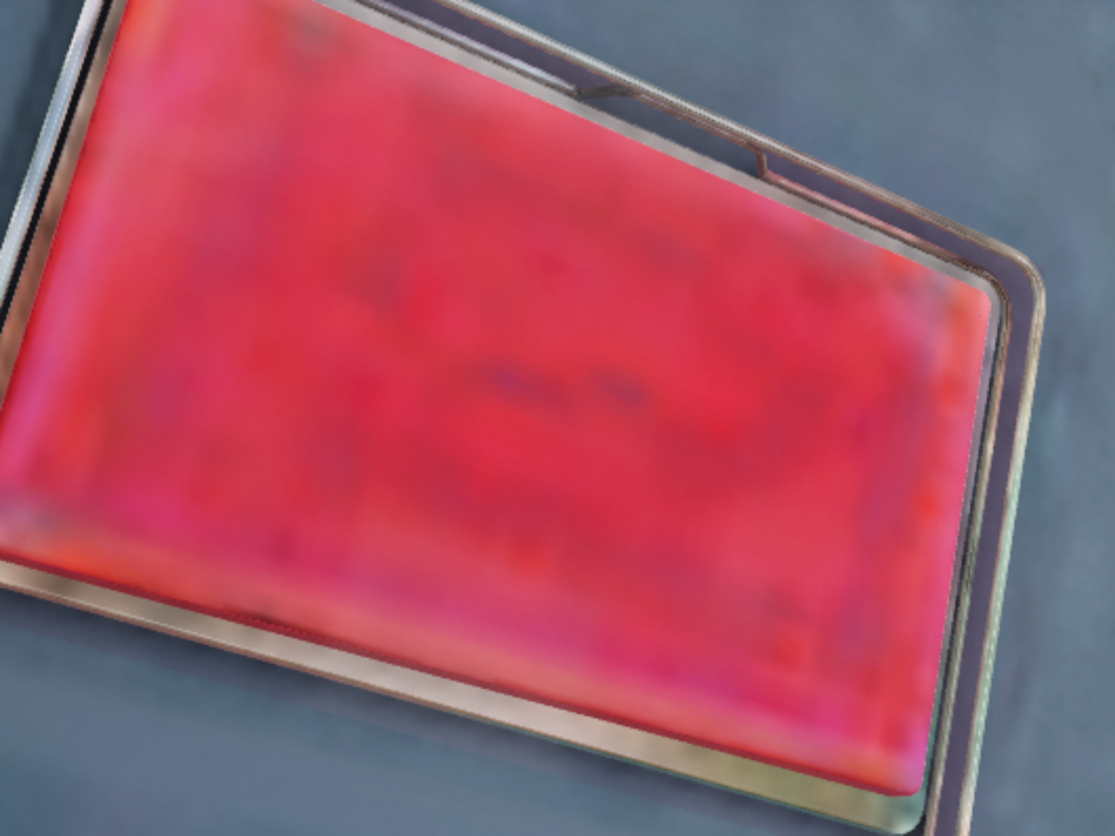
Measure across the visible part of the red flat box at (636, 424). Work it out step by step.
Actual size ≈ 12.7 cm
Edges: (2, 245), (1011, 531)
Size in pixels = sqrt((1011 - 2)^2 + (531 - 245)^2) = 1049 px
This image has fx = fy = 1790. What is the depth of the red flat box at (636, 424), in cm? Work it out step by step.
Distance from the camera = focal length * actual size / size in pixels = 1790 * 12.7 / 1049 = 21.7 cm
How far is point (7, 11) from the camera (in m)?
0.196
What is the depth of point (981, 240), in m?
0.244
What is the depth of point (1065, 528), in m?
0.257
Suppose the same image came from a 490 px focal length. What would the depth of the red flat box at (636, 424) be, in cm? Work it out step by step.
Distance from the camera = focal length * actual size / size in pixels = 490 * 12.7 / 1049 = 5.9 cm
